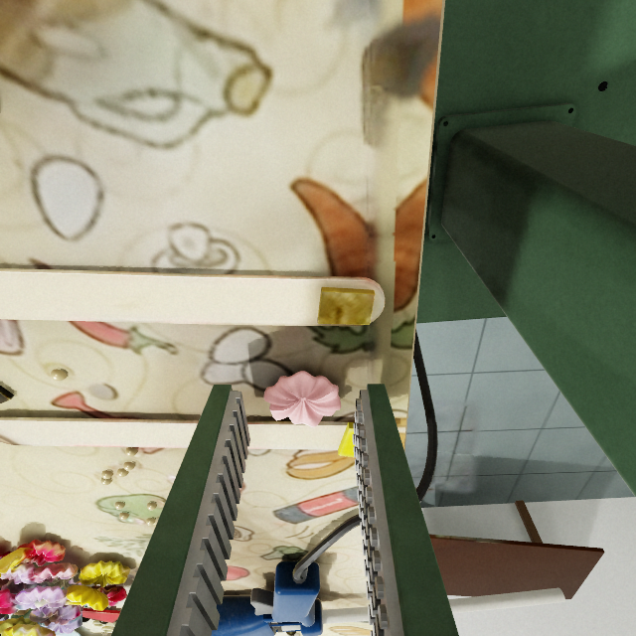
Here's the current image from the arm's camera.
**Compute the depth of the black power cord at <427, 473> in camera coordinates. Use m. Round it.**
It's about 0.16 meters away.

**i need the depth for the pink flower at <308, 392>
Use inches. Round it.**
About 4 inches.

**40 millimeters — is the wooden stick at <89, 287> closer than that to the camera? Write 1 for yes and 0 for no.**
0

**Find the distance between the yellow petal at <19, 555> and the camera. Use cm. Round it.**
17 centimeters or so.

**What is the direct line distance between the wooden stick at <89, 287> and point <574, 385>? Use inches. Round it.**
Straight line: 12 inches.

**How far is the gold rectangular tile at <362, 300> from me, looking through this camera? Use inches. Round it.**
I'd estimate 3 inches.

